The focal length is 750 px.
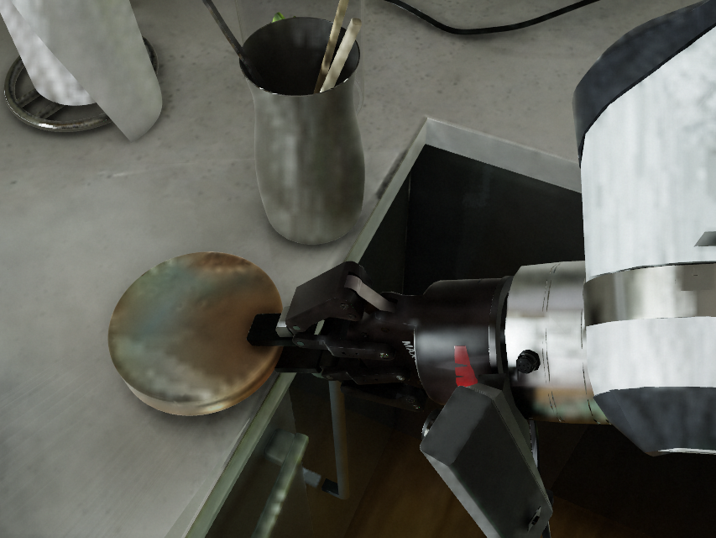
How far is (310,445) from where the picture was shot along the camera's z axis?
786 mm

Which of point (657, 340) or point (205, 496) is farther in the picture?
point (205, 496)

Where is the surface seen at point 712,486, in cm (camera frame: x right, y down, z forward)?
(48.3, 29.6, 101.7)

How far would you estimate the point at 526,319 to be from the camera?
0.389 metres

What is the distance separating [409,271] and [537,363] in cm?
54.9

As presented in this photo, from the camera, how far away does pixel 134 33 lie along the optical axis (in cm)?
65.7

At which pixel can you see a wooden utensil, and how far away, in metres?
(352, 26), 0.432 metres

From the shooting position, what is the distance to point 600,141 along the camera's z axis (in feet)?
1.015

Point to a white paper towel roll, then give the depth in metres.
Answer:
[86, 71], 0.620 metres

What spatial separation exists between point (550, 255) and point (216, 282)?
1.319ft

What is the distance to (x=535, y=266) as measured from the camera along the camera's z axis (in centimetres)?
42.0

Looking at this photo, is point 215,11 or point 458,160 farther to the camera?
point 458,160

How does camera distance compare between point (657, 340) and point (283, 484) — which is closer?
point (657, 340)

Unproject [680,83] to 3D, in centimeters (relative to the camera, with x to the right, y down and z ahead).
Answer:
(12.1, -6.9, 28.0)

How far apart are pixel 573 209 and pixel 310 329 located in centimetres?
36.4

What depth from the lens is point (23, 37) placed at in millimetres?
634

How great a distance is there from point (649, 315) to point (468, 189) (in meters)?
0.500

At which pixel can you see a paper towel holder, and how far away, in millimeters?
(14,68), 718 millimeters

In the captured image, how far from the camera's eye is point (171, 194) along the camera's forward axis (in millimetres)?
637

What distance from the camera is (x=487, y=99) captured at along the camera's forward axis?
698 mm
